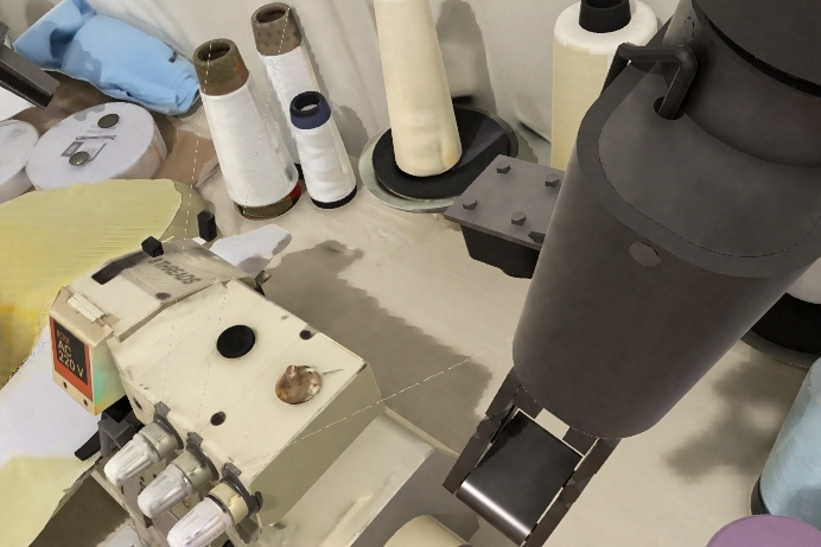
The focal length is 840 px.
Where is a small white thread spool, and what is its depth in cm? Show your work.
Position in the image: (326, 180)
Edge pixels: (301, 93), (339, 207)
Size in pixels = √((339 − 301)² + (207 − 93)²) = 120 px
Actual size ≈ 12.0 cm
Depth = focal length × actual size ÷ size in pixels = 840 × 12.0 ÷ 120 = 84.0 cm
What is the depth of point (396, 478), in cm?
46.9
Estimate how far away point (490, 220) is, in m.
0.222
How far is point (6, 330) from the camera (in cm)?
72.5
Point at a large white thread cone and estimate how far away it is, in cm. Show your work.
Position in the image: (235, 126)
Edge pixels: (199, 45), (278, 215)
Size in pixels = √((278 − 199)² + (215 − 45)²) = 187 px
Actual size ≈ 18.3 cm
Depth = focal length × actual size ÷ size in pixels = 840 × 18.3 ÷ 187 = 82.2 cm
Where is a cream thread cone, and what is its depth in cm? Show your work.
Position in the image: (413, 78)
Edge pixels: (384, 79), (444, 71)
Size in pixels = √((444 − 384)² + (79 − 71)²) = 61 px
Actual size ≈ 4.3 cm
Depth = focal length × actual size ÷ size in pixels = 840 × 4.3 ÷ 61 = 59.2 cm
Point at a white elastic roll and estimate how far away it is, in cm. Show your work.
Position in the image: (49, 159)
Edge pixels: (29, 151), (162, 137)
Size in pixels = √((162 − 29)² + (151 − 137)²) = 134 px
Actual size ≈ 15.6 cm
Depth = focal length × actual size ÷ size in pixels = 840 × 15.6 ÷ 134 = 97.8 cm
